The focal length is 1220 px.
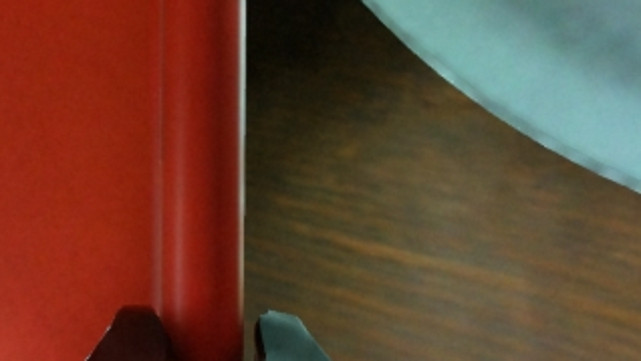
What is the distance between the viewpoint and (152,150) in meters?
0.110

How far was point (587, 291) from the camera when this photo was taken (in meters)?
0.179

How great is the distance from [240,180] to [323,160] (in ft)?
0.344

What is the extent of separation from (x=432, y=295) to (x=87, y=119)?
0.289 ft

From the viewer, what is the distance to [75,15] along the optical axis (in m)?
0.113

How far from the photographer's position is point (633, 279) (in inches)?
6.94

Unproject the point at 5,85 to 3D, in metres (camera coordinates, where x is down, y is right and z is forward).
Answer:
(-0.009, -0.031, 0.117)

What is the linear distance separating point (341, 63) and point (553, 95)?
0.051 metres

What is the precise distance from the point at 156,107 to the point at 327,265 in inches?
3.56

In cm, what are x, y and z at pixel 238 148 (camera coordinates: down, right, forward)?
(-0.2, -0.6, 9.0)

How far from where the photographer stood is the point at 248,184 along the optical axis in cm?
20.2

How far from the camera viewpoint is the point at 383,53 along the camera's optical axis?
0.622 feet

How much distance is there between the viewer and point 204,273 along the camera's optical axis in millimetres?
89

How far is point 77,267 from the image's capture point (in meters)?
0.115

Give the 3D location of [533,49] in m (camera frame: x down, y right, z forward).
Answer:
(-0.016, 0.026, 0.155)

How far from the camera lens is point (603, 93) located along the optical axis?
15.1 cm
